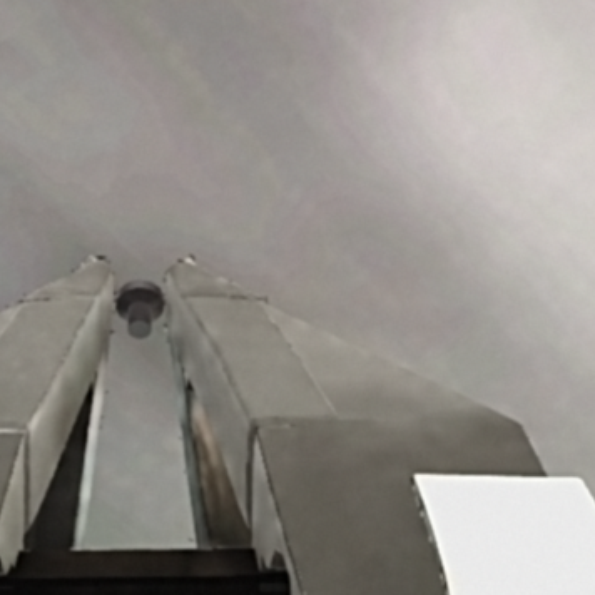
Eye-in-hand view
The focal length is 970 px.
If you stretched a string from the spot at pixel (39,493) straight to the flanged peg at (134,303), how long would it be, in cm?

About 6.9 centimetres

How much distance lies between the spot at pixel (236,539) and the spot at pixel (544,296), point to point, in cm?

About 15.1 centimetres

what is distance of the flanged peg at (134,303) to the camera
Give it in cm.

About 15.9 centimetres

Compute the norm of the vector from the spot at pixel (104,241) to the spot at pixel (199,468). Give it in cm.

About 10.6 centimetres

